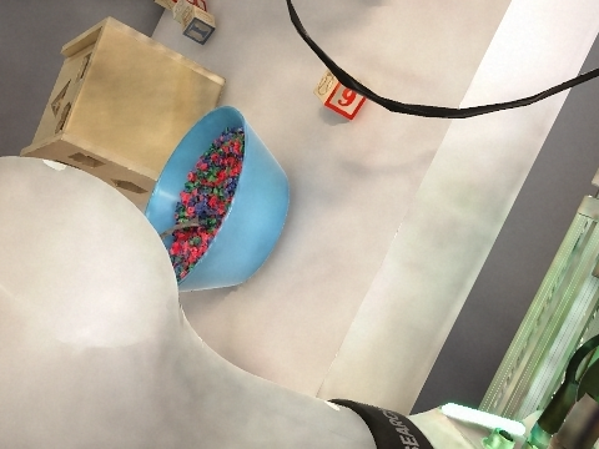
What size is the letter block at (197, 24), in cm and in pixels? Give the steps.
True size ~ 3.9 cm
Opposite edges: (184, 17), (211, 33)
Size in pixels = sqrt((211 - 184)**2 + (33 - 17)**2) = 31 px
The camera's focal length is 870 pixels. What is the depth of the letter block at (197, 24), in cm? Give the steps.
Depth = focal length * true size / size in pixels = 870 * 3.9 / 31 = 109.5 cm
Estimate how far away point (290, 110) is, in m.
0.824
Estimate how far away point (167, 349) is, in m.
0.332
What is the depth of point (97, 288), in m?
0.295
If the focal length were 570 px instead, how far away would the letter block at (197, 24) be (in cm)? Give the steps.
Depth = focal length * true size / size in pixels = 570 * 3.9 / 31 = 71.7 cm
